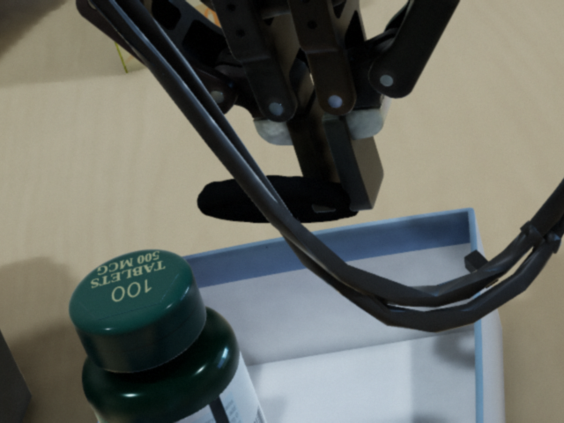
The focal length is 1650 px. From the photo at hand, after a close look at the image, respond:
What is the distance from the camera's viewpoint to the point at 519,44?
77.2cm

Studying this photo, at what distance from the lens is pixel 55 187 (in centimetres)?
78.1

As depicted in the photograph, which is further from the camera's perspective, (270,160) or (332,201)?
(270,160)

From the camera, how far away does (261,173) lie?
342mm

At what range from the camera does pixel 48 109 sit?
846mm

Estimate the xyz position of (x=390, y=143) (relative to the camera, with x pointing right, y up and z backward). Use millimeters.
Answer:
(48, 30, -734)

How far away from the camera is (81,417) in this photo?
63.7 centimetres

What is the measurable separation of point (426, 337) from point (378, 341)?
0.060 feet

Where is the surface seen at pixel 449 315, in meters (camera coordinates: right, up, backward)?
(0.039, -0.024, -0.385)

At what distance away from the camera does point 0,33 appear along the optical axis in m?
0.94

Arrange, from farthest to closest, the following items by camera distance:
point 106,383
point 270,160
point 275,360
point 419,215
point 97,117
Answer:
1. point 97,117
2. point 270,160
3. point 275,360
4. point 419,215
5. point 106,383

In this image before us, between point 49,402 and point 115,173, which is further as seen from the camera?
point 115,173

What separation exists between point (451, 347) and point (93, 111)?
0.955ft

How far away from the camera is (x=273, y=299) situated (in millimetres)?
611

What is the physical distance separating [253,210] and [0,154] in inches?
11.66

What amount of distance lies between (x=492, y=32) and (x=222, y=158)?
1.561 feet

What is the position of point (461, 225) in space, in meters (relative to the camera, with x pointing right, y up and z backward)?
(0.063, -0.005, -0.584)

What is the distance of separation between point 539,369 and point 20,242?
268mm

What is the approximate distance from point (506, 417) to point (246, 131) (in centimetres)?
24.7

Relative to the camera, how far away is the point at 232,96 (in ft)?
1.70

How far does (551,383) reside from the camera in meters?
0.58

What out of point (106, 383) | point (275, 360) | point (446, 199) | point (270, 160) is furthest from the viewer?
point (270, 160)

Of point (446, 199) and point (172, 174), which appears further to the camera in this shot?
point (172, 174)
